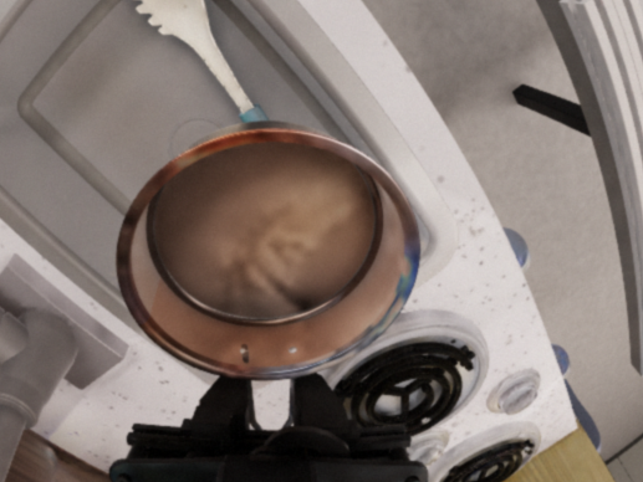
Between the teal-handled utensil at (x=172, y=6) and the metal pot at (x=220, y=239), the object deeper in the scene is the teal-handled utensil.
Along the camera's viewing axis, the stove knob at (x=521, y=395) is 31.6 centimetres out.
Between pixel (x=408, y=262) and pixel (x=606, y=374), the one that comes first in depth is pixel (x=408, y=262).
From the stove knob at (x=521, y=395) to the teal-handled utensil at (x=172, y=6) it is 38.5 centimetres.
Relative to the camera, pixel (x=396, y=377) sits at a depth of 26.3 centimetres.
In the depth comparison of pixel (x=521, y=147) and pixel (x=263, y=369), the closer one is pixel (x=263, y=369).
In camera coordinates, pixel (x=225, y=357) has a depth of 15.5 centimetres.
